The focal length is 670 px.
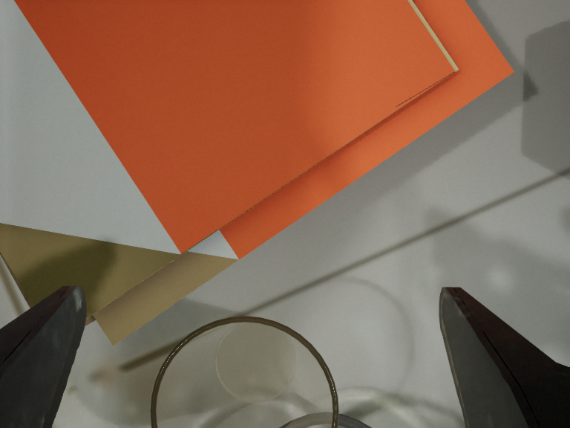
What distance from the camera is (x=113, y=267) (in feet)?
0.82

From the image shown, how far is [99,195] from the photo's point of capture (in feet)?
0.82

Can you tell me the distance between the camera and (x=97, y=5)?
25.2 centimetres

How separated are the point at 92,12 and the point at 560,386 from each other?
22.4cm

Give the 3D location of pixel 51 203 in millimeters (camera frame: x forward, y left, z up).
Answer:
(252, 87, 4)

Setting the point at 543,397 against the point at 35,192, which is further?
the point at 35,192

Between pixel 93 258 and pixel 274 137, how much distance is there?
0.268 ft

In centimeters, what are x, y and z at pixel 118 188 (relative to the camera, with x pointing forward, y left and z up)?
(25.1, 6.2, 1.0)

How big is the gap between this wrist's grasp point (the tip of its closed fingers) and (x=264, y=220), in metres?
0.14

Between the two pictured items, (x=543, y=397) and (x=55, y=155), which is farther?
(x=55, y=155)

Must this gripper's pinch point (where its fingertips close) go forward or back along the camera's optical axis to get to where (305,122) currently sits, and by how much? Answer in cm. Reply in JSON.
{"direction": "forward", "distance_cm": 13.5}

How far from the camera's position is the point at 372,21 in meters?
0.25

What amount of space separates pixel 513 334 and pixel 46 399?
6.5 cm

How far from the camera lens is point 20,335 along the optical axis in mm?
90

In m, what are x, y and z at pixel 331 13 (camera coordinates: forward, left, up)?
(0.249, -0.017, 0.074)

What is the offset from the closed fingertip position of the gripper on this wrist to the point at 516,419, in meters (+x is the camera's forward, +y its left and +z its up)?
(-0.039, -0.030, -0.009)

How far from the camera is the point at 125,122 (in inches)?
9.89

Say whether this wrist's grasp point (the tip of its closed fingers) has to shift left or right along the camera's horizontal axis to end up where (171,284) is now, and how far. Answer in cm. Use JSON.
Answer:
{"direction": "left", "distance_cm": 4.0}

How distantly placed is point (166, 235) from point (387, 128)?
92 mm

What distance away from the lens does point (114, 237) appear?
0.25 metres

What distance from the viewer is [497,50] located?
0.827ft

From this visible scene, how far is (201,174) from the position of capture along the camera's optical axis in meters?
0.25

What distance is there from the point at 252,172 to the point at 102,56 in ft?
0.23

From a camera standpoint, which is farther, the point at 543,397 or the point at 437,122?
the point at 437,122
